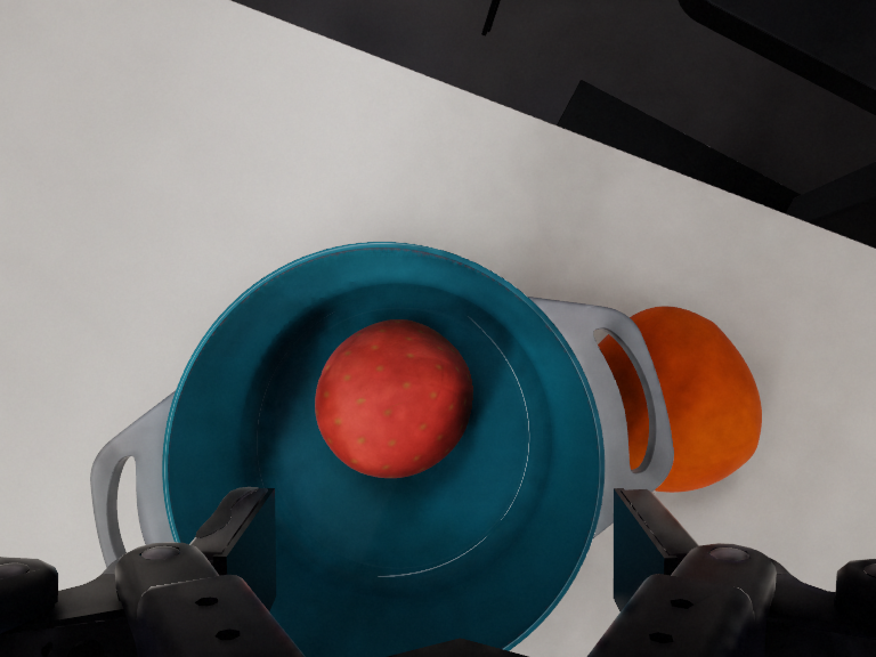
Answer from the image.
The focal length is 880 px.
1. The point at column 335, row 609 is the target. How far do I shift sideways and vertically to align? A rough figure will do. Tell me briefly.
Jog 3 centimeters to the left and 6 centimeters down.
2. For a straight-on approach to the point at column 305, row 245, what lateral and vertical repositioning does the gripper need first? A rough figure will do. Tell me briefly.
Shift it 5 centimeters to the left and 5 centimeters up.
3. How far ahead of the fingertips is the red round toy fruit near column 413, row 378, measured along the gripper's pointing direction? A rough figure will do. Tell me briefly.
About 9 centimeters along the axis.
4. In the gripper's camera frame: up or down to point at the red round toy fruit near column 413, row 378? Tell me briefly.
That's a move up.
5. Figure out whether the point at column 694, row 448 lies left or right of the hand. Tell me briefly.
My answer: right.
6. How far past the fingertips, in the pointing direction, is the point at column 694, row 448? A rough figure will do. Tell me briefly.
9 centimeters or so.
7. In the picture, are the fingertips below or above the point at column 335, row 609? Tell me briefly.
In the picture, the fingertips are above the point at column 335, row 609.
